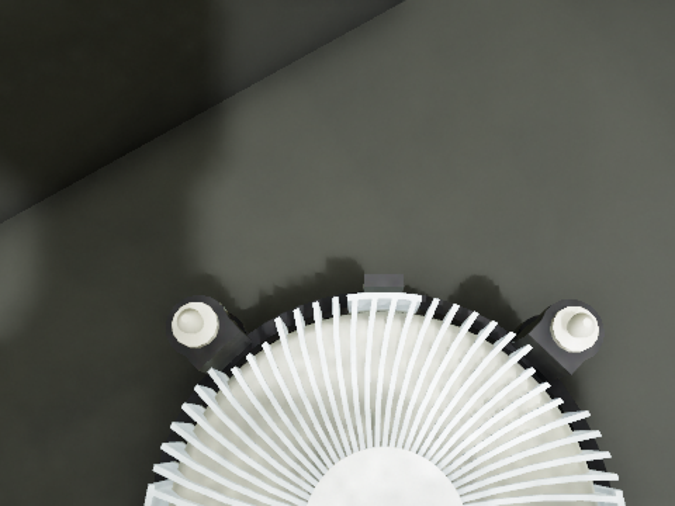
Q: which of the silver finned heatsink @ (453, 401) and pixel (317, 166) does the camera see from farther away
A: Pixel (317, 166)
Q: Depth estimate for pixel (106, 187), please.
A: About 18.7 centimetres
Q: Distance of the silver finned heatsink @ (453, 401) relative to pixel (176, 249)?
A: About 9.4 centimetres
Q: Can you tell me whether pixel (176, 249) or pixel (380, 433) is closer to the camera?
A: Pixel (380, 433)
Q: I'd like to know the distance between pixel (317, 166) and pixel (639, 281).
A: About 9.5 centimetres
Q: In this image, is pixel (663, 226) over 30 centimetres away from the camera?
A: Nope
